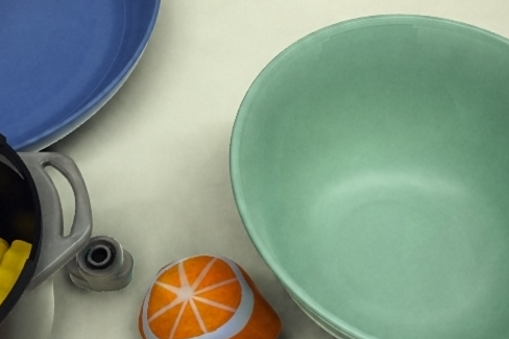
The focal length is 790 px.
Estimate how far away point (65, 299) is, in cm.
36.6
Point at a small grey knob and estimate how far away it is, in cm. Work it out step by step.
Pixel: (99, 257)
Edge pixels: (84, 288), (121, 247)
Size in pixels = √((121 − 84)² + (288 − 247)²) = 55 px
Actual size ≈ 2.7 cm
Distance = focal length × actual size ÷ size in pixels = 790 × 2.7 ÷ 55 = 38.8 cm
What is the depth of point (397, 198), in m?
0.399
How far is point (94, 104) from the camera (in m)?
0.384
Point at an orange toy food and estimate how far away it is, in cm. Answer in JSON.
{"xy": [209, 309], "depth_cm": 32.4}
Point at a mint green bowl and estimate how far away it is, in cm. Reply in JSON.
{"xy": [390, 208], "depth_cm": 39.6}
